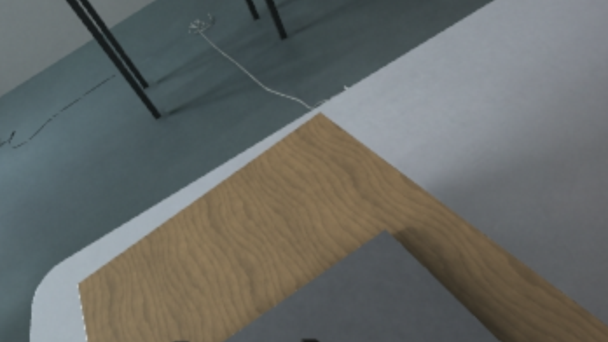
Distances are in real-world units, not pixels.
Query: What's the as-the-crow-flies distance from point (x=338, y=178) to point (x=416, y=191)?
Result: approx 0.043 m
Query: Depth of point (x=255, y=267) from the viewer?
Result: Its depth is about 0.227 m.
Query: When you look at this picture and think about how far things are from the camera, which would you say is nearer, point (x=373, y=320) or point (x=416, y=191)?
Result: The closer one is point (x=373, y=320).
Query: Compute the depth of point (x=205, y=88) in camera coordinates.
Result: 1.949 m from the camera.
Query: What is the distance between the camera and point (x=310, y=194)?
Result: It's about 0.248 m away.
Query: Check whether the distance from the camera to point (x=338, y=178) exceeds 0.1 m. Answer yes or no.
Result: yes
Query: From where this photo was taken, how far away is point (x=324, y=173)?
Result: Its depth is about 0.255 m.
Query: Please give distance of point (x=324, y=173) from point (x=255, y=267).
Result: Around 0.069 m, point to point.
